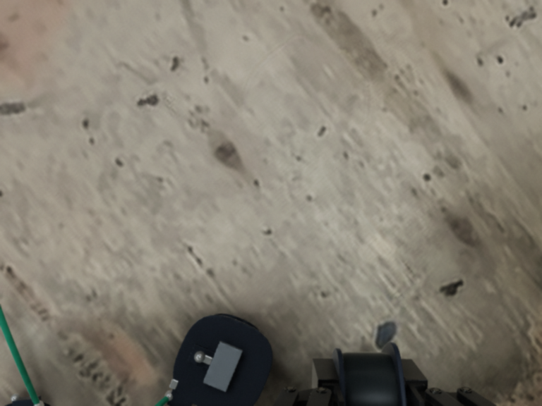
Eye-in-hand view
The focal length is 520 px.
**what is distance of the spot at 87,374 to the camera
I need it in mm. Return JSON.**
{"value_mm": 216}

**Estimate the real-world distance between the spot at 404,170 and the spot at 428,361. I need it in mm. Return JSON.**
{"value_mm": 81}

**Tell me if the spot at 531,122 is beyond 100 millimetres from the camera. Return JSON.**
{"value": true}

